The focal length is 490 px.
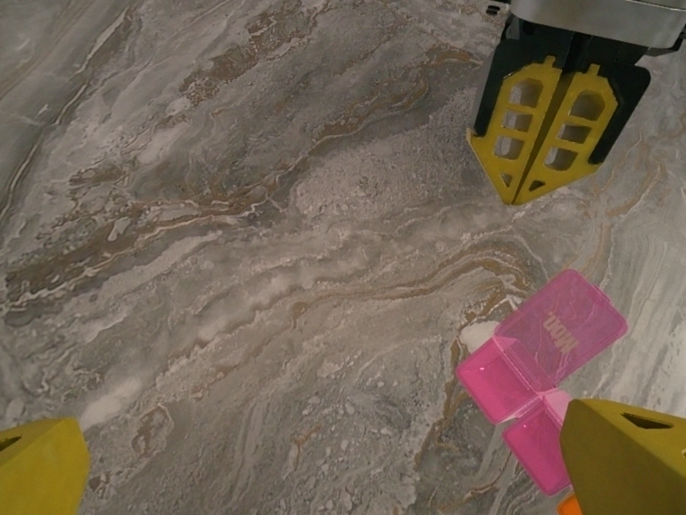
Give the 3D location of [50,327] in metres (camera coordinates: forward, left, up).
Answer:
(0.246, 0.147, -0.035)

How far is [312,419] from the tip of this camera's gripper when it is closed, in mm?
135

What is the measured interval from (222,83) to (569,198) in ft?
0.74

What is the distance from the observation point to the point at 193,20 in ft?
1.16

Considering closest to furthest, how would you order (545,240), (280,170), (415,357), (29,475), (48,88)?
(29,475) < (415,357) < (545,240) < (280,170) < (48,88)

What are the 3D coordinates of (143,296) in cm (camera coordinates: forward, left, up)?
(25.3, 10.3, -2.0)

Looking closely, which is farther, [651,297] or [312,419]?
[651,297]

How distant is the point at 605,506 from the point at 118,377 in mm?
215

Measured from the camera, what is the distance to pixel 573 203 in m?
0.27

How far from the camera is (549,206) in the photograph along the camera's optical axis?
272 mm

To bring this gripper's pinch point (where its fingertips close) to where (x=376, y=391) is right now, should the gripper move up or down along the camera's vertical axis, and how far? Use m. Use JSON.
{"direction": "down", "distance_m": 0.029}

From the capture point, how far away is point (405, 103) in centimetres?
31.1

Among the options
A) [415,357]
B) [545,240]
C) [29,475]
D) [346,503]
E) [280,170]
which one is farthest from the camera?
[280,170]

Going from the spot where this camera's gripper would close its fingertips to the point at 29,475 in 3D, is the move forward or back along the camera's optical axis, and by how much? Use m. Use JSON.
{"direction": "back", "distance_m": 0.019}

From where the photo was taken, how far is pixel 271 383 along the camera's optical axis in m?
0.23

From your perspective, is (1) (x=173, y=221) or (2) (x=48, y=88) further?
(2) (x=48, y=88)

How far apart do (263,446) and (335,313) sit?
70 millimetres

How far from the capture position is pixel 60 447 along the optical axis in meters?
0.08

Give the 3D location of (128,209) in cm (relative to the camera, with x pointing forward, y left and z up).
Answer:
(27.9, 12.2, 2.7)

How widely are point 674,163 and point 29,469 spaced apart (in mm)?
330

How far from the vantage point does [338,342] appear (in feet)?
0.78

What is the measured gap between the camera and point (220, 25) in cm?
35.0

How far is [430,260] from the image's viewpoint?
25.9 cm

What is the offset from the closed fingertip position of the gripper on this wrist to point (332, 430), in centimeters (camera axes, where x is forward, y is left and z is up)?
(12.6, 0.2, -4.5)

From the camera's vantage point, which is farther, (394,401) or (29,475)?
(394,401)

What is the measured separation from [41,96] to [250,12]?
15.4cm
